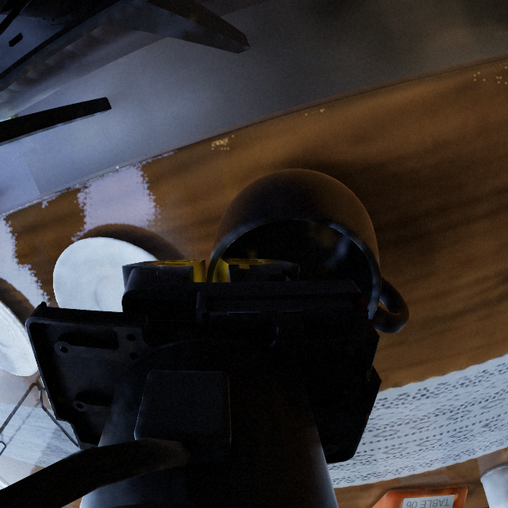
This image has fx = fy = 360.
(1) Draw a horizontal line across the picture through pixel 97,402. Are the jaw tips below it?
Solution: no
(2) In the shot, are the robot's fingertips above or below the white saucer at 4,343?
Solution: above
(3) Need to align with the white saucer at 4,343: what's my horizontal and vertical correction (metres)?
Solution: left by 0.253 m; down by 0.173 m
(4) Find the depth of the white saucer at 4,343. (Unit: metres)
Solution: approx. 0.364 m
